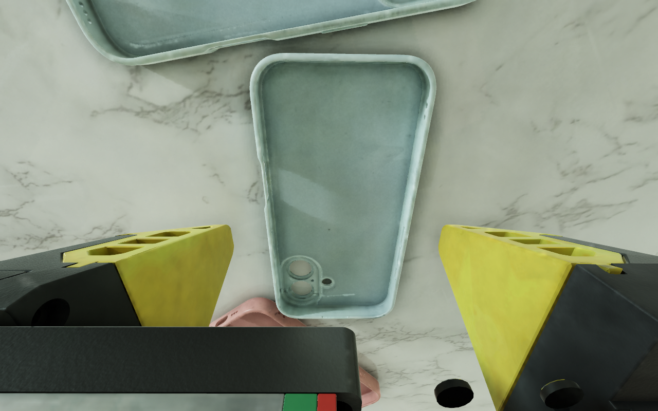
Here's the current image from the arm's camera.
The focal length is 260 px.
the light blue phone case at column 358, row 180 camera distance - 5.2 inches
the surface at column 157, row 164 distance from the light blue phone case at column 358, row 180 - 4.0 inches
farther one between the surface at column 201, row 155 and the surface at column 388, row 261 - the surface at column 388, row 261
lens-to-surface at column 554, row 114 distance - 4.7 inches
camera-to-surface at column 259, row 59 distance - 4.3 inches
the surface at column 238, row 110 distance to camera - 4.7 inches
